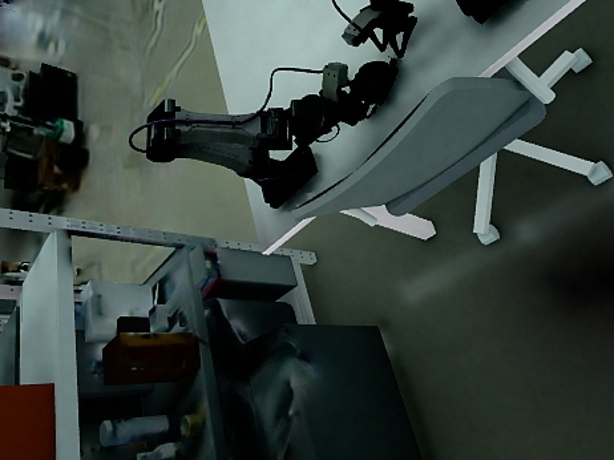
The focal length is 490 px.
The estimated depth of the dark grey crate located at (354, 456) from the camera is 1.56 metres.
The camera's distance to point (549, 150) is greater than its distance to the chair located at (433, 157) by 0.34 metres.
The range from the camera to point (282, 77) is 1.47 metres.
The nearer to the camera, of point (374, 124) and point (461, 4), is point (461, 4).
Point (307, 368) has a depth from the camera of 1.62 metres.
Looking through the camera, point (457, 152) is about 1.22 metres away.
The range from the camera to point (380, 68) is 1.10 metres.
